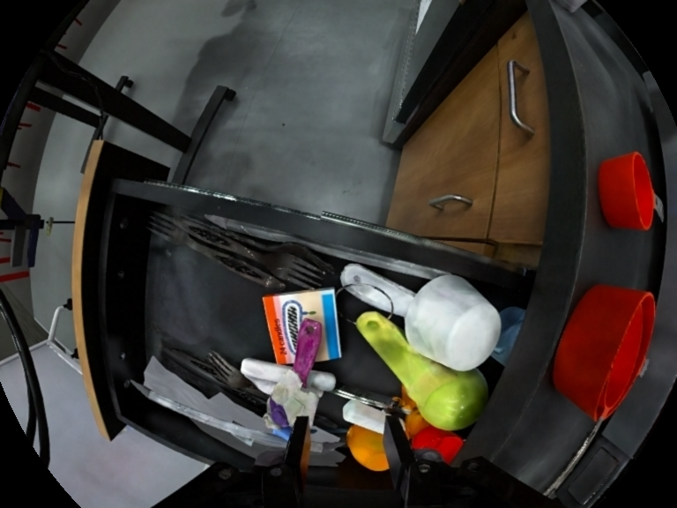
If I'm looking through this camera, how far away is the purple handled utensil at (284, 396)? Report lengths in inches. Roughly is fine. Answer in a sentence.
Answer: The purple handled utensil at (284, 396) sits 8 inches from the camera.
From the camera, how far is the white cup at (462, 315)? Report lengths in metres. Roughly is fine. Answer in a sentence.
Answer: The range from the camera to the white cup at (462, 315) is 0.17 metres.
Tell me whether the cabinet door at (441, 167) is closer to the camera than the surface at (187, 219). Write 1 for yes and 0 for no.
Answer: 0
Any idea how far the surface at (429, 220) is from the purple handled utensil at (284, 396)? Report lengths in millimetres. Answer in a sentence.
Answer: The direct distance between the surface at (429, 220) and the purple handled utensil at (284, 396) works out to 403 millimetres.
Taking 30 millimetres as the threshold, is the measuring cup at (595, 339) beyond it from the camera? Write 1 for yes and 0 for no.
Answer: 1
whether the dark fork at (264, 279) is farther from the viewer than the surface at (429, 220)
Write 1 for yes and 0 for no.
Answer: 0
